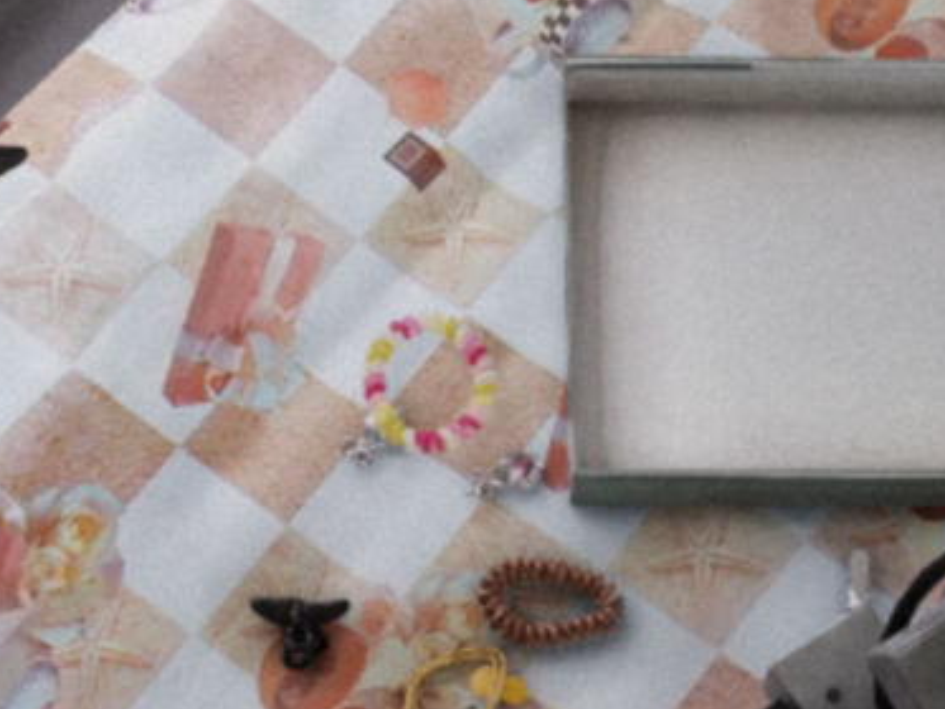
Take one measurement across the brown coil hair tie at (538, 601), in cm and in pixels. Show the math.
Real size ≈ 6.6 cm
Edge pixels: (476, 596), (623, 610)
Size in the image = √((623 − 476)² + (610 − 596)²) = 148 px
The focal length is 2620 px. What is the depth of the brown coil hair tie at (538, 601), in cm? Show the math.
Distance = focal length × real size / size in the image = 2620 × 6.6 / 148 = 116.8 cm
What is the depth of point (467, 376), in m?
1.233
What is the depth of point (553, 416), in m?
1.224
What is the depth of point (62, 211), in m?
1.255
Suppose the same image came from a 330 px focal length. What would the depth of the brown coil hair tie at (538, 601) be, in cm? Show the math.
Distance = focal length × real size / size in the image = 330 × 6.6 / 148 = 14.7 cm
